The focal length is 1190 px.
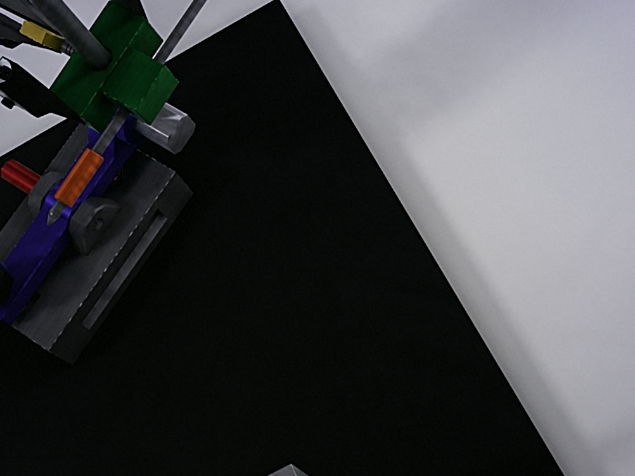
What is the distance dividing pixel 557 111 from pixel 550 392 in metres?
0.15

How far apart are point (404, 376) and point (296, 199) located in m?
0.11

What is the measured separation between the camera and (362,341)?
0.58 meters

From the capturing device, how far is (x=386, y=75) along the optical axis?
656 mm

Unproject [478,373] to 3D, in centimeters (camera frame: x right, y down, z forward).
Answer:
(7.6, 6.4, 56.4)

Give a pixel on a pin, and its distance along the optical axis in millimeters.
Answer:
(9,169), 608 millimeters

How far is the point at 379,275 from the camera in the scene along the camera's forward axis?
1.943ft

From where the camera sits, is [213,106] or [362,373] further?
[213,106]

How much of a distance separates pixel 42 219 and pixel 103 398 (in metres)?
0.10

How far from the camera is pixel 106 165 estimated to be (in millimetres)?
593

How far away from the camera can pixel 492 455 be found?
1.803 feet

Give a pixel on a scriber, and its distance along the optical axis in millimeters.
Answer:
(74, 190), 517 millimeters

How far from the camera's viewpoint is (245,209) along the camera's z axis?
0.62 meters

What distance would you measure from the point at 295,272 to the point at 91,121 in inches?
5.35

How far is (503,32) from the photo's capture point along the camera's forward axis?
2.129ft

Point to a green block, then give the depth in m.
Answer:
(94,90), 0.520 m

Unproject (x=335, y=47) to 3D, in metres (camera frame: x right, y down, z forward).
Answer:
(0.010, -0.108, 0.669)

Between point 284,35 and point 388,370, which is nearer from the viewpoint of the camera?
point 388,370

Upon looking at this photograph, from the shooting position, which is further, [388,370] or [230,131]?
[230,131]

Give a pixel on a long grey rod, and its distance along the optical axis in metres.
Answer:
[96, 55], 0.515 metres

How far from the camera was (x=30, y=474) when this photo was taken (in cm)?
59.7
